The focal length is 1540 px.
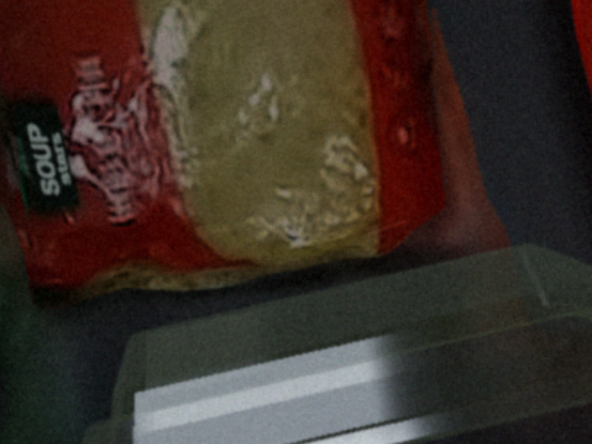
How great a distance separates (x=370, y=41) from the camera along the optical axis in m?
0.710

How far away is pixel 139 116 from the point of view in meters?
0.704

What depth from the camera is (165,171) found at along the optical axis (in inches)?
27.60

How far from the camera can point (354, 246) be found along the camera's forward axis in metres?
0.714

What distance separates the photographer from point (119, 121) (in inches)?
27.65

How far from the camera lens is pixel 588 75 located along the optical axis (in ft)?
2.093

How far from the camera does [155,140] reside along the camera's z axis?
70.0 centimetres

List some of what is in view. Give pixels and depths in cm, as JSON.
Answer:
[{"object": "red pasta bag", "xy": [157, 120], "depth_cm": 70.3}]

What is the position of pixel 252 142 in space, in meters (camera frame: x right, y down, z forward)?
(-0.020, -0.036, 0.698)

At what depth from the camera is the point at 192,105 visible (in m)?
0.699
